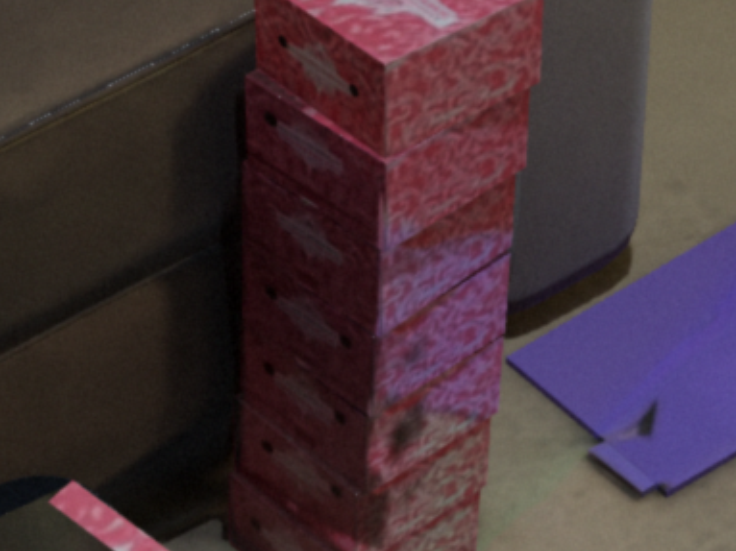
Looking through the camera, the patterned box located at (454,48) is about 191 centimeters away.
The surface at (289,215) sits 204 centimeters from the camera.
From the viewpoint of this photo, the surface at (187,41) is 202 centimeters away.
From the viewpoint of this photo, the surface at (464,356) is 213 centimeters away.
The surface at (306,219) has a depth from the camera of 202 centimeters.
